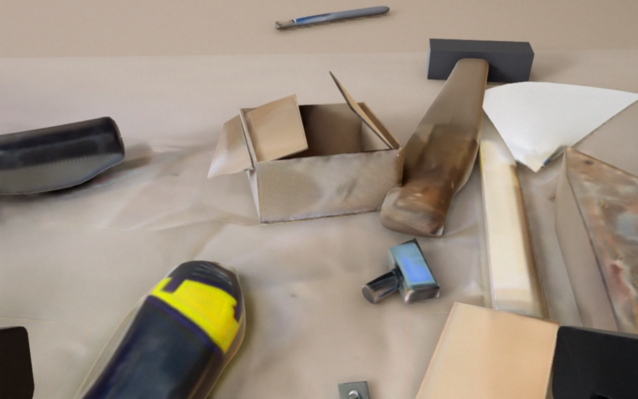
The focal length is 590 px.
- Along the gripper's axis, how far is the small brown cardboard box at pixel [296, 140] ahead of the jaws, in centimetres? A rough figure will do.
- Something like 22 cm.
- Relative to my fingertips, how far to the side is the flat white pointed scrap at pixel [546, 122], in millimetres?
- It's 161 mm right.
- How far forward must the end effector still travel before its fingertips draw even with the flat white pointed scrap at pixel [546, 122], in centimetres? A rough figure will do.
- Estimated 30 cm.
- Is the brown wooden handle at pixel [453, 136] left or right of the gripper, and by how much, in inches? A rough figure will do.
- Best guess: 3 in right.
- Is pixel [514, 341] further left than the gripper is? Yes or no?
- no
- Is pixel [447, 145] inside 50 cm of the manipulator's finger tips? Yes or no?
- yes
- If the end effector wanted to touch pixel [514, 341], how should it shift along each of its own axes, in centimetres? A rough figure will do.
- Move the gripper 8 cm right, 5 cm down and 11 cm forward.
